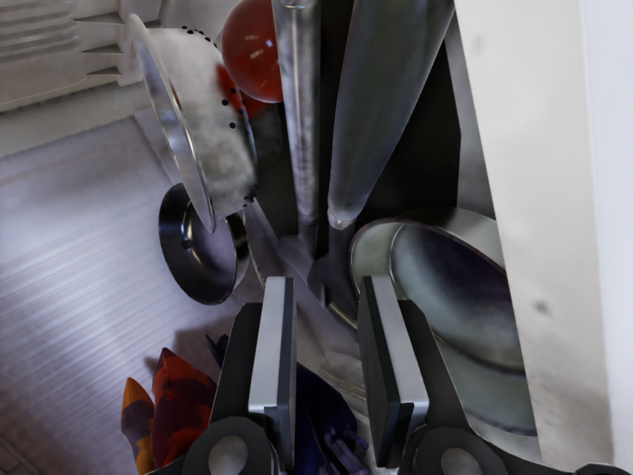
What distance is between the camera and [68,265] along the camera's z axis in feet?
0.793

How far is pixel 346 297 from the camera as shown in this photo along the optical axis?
19.4cm

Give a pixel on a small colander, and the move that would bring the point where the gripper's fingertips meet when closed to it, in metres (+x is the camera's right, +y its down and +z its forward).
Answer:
[234,123], offset (-0.037, -0.063, 0.044)

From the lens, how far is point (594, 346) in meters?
0.064

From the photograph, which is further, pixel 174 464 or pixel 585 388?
pixel 585 388

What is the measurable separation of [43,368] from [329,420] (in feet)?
0.726

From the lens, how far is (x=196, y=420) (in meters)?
0.155

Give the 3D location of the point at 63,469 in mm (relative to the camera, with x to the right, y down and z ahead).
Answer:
(-200, 183, 254)

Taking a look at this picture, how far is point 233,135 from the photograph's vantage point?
131 mm

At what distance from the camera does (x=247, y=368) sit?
0.201ft

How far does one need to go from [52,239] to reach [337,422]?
235 millimetres

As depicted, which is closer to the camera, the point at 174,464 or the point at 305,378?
the point at 174,464

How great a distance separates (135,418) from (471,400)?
192mm

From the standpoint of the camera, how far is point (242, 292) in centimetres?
31.3

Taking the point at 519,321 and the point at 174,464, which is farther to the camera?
the point at 519,321

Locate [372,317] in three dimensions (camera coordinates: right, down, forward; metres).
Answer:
(0.012, 0.017, 0.067)

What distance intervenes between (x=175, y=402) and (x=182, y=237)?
0.429 ft

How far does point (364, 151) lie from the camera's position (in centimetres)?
9.4
